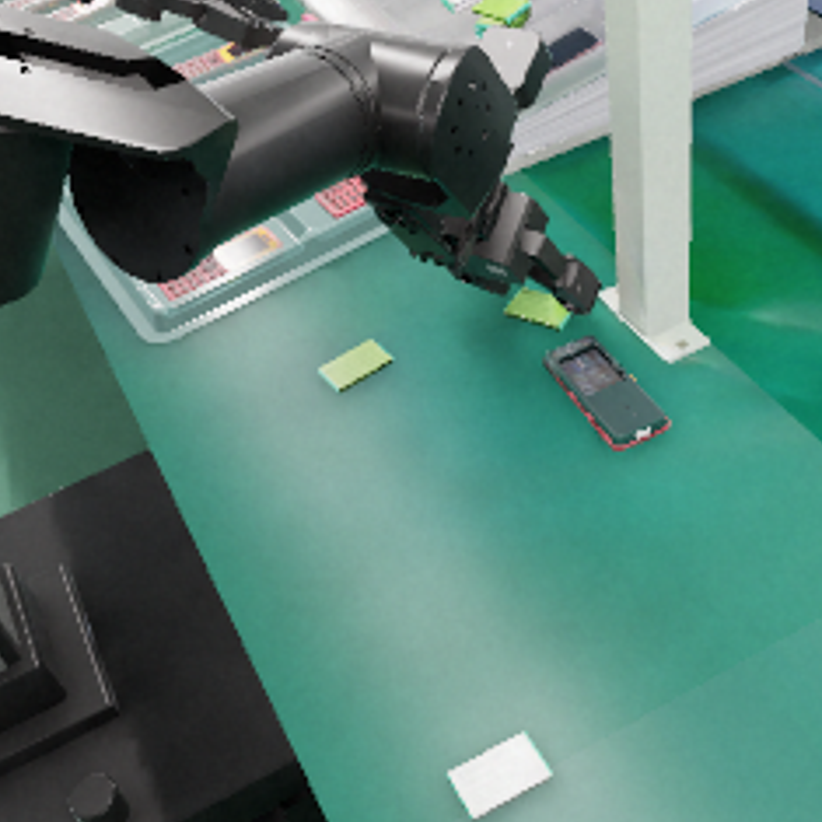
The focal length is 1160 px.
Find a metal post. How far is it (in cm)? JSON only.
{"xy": [655, 8], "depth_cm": 75.1}
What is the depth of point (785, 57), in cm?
119.3
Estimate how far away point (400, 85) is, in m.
0.63
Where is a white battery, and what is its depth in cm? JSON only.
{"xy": [498, 788], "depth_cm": 70.5}
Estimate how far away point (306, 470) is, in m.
0.92
